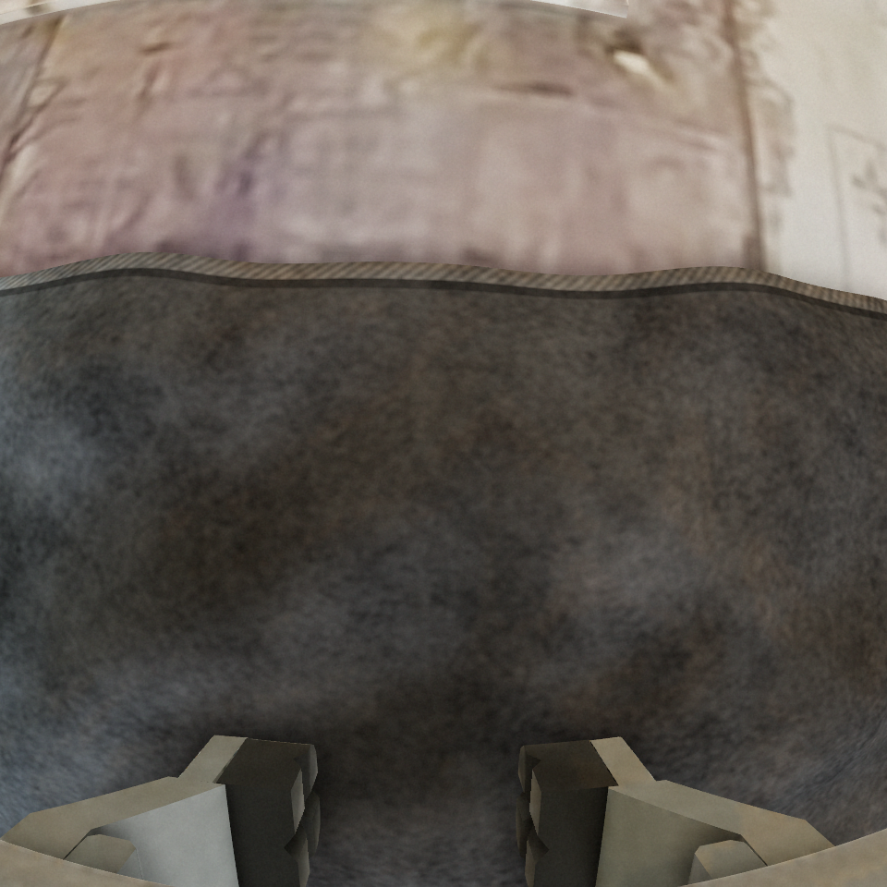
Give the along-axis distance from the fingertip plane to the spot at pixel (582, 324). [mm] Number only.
18
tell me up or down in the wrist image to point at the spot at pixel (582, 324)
up
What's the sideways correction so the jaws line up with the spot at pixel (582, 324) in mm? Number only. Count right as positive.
+28
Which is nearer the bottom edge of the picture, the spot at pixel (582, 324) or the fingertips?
the fingertips
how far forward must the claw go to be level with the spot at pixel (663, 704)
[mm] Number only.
11
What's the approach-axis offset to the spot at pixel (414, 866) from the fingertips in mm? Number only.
9
